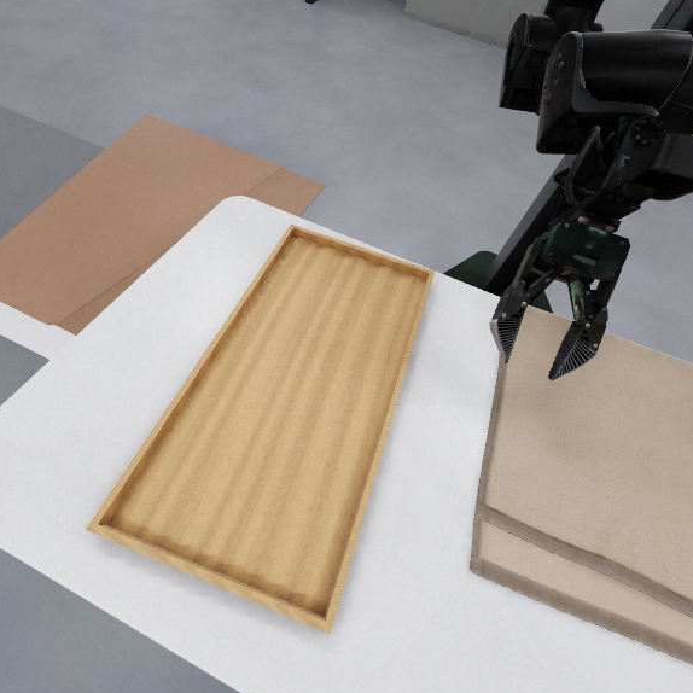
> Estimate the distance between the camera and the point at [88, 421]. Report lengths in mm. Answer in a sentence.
The distance between the lens and the point at [88, 421] is 394 mm.
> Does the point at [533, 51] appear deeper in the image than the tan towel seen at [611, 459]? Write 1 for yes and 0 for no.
1
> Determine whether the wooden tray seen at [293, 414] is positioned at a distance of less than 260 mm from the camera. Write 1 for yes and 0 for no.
0
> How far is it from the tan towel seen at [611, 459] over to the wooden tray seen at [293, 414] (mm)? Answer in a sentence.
The vector from the tan towel seen at [611, 459] to the wooden tray seen at [293, 414] has a length of 428 mm.
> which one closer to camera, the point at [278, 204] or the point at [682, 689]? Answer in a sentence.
Comparing how far the point at [278, 204] and the point at [682, 689] are from the camera, the nearer is the point at [682, 689].
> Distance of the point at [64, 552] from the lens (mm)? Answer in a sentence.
The distance from the camera to the point at [64, 552] comes out to 325 mm.
